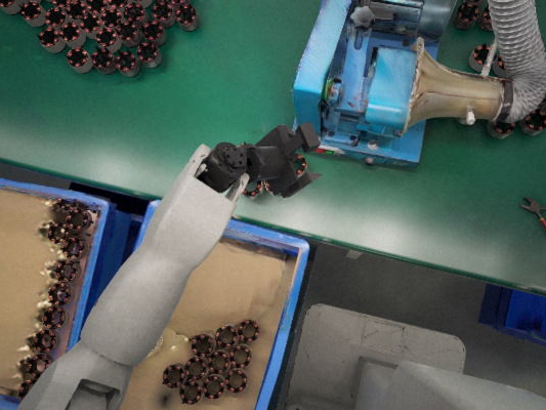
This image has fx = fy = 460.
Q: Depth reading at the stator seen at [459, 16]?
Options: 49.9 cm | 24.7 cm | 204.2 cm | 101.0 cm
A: 101.0 cm
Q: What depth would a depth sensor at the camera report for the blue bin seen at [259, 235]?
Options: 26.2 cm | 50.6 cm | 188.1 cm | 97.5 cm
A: 97.5 cm
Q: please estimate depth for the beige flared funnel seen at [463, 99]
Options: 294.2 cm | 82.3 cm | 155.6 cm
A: 82.3 cm
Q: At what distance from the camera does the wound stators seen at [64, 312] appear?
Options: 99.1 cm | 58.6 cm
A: 99.1 cm
